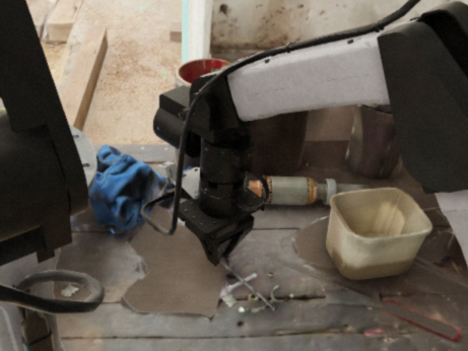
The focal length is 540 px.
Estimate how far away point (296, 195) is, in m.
0.845
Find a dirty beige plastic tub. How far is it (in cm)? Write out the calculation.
Position in the image: (376, 244)
Opposite edges: (326, 238), (432, 226)
Span in pixels = sqrt((432 - 326)**2 + (238 - 226)**2) = 107 px
True span ~ 13.9 cm
Depth = focal length * true span / span in pixels = 540 * 13.9 / 107 = 70.1 cm
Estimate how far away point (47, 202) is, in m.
0.270
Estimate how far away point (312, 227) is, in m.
0.833
